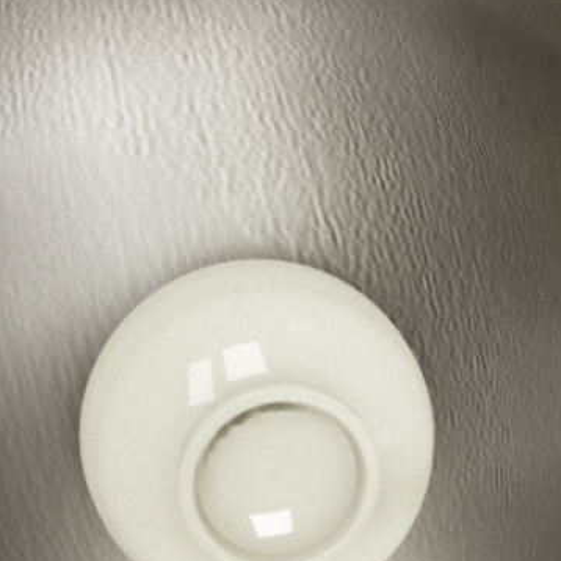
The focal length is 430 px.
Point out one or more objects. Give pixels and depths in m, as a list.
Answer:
- white bowl (267, 417): 0.107 m

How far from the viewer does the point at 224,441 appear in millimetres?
105

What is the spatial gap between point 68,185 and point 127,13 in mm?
94

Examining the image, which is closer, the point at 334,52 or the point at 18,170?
the point at 18,170

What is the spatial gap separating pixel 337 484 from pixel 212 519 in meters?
0.036

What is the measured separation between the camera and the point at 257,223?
0.540 feet

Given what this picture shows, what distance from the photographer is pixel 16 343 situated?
0.143 m

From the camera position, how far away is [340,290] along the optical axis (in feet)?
0.459

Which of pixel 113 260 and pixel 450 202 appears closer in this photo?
pixel 113 260

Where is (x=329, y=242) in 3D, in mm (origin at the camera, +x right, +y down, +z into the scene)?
(19, -15, 168)

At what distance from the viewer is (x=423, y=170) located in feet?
0.592

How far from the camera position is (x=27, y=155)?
6.10 inches

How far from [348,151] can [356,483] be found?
12.9cm

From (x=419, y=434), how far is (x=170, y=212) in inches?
4.63

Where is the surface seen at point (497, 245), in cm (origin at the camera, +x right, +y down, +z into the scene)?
(9.9, -2.0, 18.2)

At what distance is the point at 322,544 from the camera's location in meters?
0.102

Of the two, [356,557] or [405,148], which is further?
[405,148]

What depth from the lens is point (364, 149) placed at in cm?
17.7
